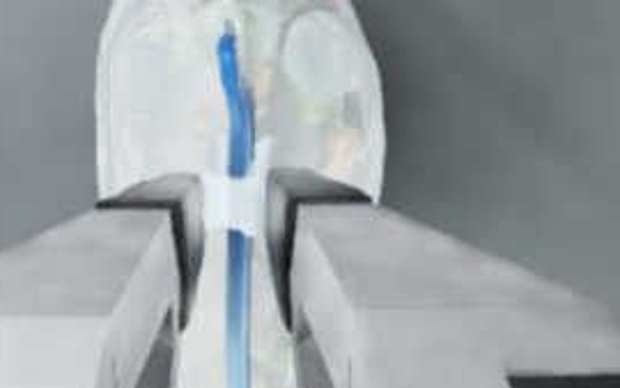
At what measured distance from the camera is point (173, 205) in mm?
141

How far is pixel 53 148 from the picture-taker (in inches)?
12.77

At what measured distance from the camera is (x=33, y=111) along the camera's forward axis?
1.037 ft

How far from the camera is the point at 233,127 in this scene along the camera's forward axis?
0.503 feet

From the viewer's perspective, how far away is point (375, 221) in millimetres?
129

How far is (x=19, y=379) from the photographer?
85mm

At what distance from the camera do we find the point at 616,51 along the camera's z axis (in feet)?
1.048

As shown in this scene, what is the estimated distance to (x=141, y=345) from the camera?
0.111 meters

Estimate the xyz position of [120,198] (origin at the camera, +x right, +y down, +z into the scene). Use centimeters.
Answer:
(-2.8, 0.1, 14.1)

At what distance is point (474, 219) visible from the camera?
0.352 m
